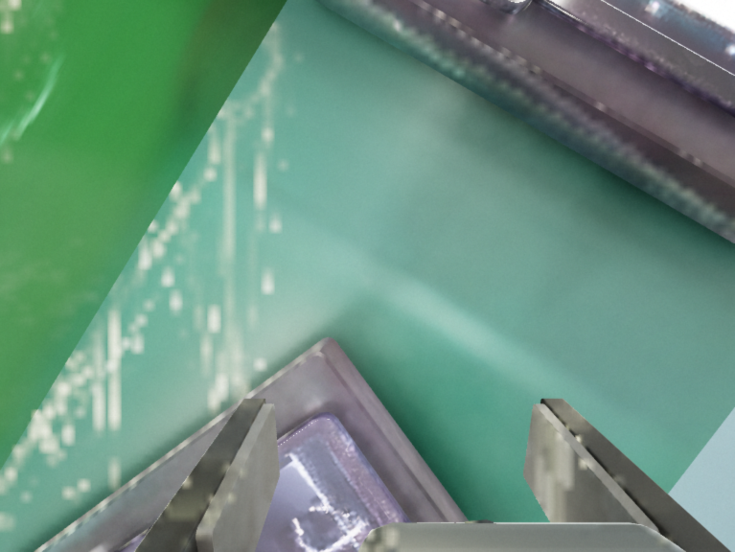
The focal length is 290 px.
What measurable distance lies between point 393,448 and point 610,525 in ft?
0.431

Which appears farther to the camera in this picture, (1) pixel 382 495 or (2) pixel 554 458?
(1) pixel 382 495

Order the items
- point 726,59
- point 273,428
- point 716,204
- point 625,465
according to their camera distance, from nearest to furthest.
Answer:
point 625,465
point 273,428
point 726,59
point 716,204

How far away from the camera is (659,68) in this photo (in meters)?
0.119

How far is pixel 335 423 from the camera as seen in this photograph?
12.9 centimetres

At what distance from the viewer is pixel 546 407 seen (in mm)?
85

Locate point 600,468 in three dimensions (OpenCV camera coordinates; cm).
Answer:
(5.2, 4.3, 6.5)

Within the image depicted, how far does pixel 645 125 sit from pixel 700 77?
23 millimetres

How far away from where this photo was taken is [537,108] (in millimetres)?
145

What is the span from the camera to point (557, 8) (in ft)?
0.391

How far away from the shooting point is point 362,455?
0.432 feet

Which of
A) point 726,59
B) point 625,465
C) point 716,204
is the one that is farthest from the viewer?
point 716,204

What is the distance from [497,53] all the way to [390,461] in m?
0.191

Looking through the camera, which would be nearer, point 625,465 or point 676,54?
point 625,465

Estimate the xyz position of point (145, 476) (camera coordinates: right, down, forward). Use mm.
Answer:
(-109, 99, 142)

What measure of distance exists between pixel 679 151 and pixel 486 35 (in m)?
0.097

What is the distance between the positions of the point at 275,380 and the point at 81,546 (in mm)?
129

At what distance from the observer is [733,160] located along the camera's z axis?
0.124 metres

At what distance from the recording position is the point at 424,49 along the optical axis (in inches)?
5.88

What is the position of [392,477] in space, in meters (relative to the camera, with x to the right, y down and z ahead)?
(0.011, 0.095, 0.136)

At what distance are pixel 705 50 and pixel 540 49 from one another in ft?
0.204

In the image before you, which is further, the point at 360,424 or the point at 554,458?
the point at 360,424

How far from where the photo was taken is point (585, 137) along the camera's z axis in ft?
0.475
